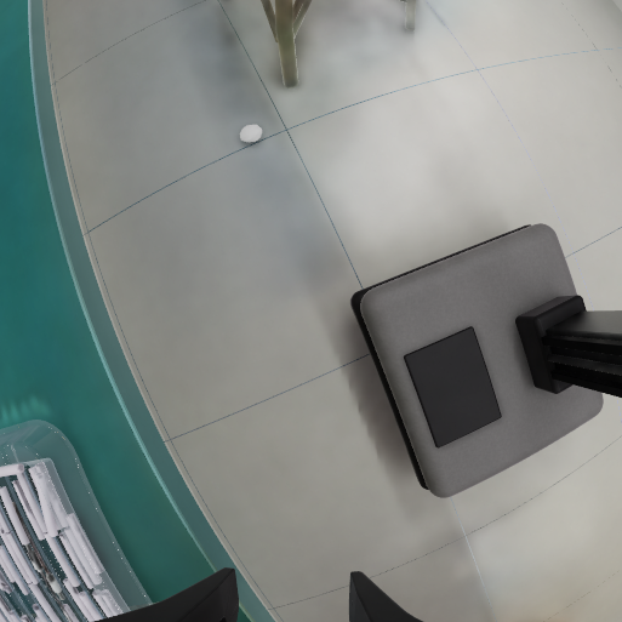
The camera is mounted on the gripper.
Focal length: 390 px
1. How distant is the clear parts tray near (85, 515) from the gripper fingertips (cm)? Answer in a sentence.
I'd put it at 13.2 centimetres.
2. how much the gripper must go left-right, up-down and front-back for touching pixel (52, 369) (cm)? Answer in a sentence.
It needs 13.1 centimetres left, 4.6 centimetres up and 8.0 centimetres forward.
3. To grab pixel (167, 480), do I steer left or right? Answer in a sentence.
The answer is left.
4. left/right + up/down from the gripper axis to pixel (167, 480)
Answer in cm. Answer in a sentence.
To line the gripper up with pixel (167, 480) in its own frame, it should move 7.0 centimetres left and 1.1 centimetres down.
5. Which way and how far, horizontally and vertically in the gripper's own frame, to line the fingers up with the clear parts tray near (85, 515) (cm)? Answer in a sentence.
Aligning the claw with the clear parts tray near (85, 515) in gripper coordinates takes 11.1 centimetres left and 2.7 centimetres down.
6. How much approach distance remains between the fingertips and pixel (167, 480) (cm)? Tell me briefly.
Something like 9.0 centimetres.
